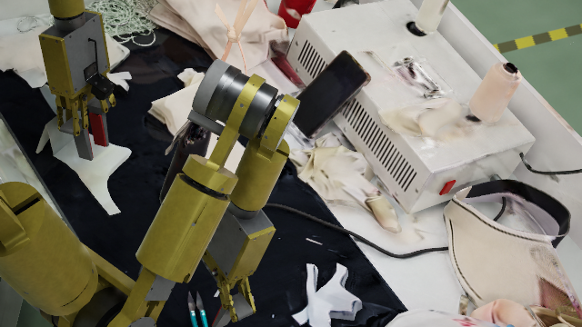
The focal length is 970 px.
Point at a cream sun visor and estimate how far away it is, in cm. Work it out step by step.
Pixel: (512, 266)
Opposite edges: (451, 261), (555, 249)
Size in the image = √((555 - 451)² + (261 - 249)²) = 105 px
True size ≈ 16.7 cm
Distance = focal length · true size / size in the image = 970 · 16.7 / 105 = 154.3 cm
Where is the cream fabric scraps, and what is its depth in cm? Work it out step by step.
Pixel: (337, 173)
Opposite edges: (311, 149), (401, 232)
Size in the image = √((401 - 311)² + (232 - 149)²) = 122 px
True size ≈ 20.6 cm
Distance = focal length · true size / size in the image = 970 · 20.6 / 122 = 163.8 cm
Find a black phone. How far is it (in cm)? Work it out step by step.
Pixel: (321, 107)
Opposite edges: (296, 126), (359, 63)
Size in the image = √((359 - 296)² + (126 - 63)²) = 89 px
True size ≈ 15.7 cm
Distance = focal length · true size / size in the image = 970 · 15.7 / 89 = 171.1 cm
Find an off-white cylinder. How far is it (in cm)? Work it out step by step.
Pixel: (424, 24)
Opposite edges: (420, 8), (440, 18)
Size in the image = √((440 - 420)² + (18 - 8)²) = 22 px
True size ≈ 4.3 cm
Distance = focal length · true size / size in the image = 970 · 4.3 / 22 = 189.6 cm
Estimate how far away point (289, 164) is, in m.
1.622
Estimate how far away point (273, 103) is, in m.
1.077
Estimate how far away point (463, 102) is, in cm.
172.2
